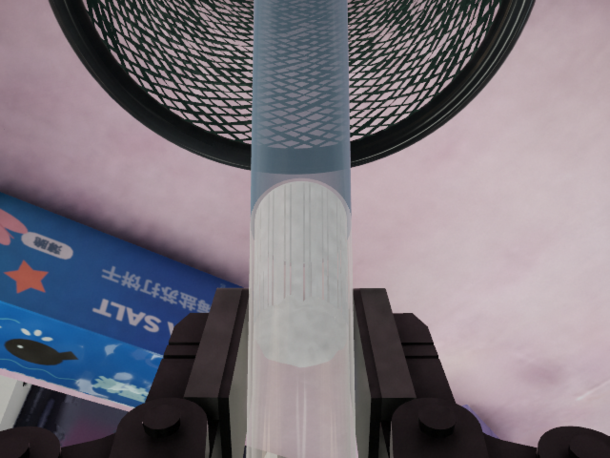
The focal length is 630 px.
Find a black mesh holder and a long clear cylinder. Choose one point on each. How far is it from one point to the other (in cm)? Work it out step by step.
Black mesh holder: pixel (119, 78), depth: about 12.7 cm
Long clear cylinder: pixel (317, 264), depth: about 11.4 cm
Difference across the image: about 5.4 cm
Depth difference = 12.7 - 11.4 = 1.3 cm
Total distance = sqrt(difference across the image^2 + depth difference^2) = sqrt(5.4^2 + 1.3^2) = 5.6 cm
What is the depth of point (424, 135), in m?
0.136
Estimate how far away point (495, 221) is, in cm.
28.1
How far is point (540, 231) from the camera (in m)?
0.285
